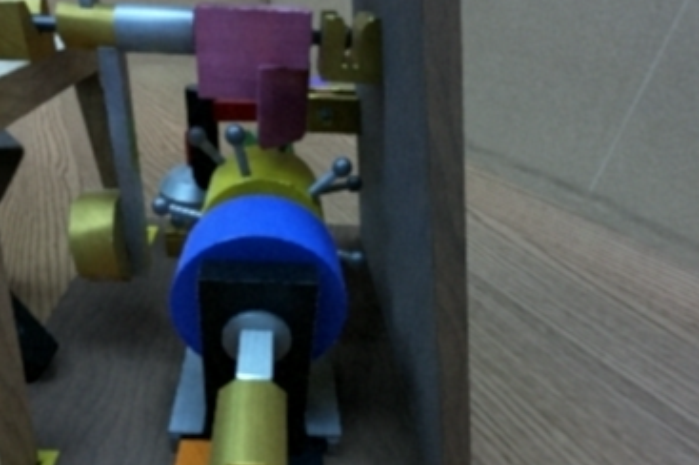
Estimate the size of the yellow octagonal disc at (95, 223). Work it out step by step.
Real span ~ 3.5 cm
Endpoints: (90, 188), (103, 279)
Span in the image = sqrt((103 - 90)**2 + (279 - 188)**2) = 92 px
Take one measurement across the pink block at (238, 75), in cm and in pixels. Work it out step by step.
Real span ~ 3.6 cm
Endpoints: (198, 74), (310, 78)
Span in the image = sqrt((310 - 198)**2 + (78 - 74)**2) = 112 px
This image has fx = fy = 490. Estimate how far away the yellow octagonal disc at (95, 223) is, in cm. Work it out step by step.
Distance from the camera = focal length * real span / span in the image = 490 * 3.5 / 92 = 18.6 cm
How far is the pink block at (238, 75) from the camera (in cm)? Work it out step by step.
Distance from the camera = focal length * real span / span in the image = 490 * 3.6 / 112 = 15.8 cm
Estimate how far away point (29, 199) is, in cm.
37.4
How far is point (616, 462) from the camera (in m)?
0.197
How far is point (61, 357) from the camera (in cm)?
19.8
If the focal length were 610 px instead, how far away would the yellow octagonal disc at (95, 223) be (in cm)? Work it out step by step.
Distance from the camera = focal length * real span / span in the image = 610 * 3.5 / 92 = 23.2 cm
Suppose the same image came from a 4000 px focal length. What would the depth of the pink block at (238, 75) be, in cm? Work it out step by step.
Distance from the camera = focal length * real span / span in the image = 4000 * 3.6 / 112 = 128.6 cm
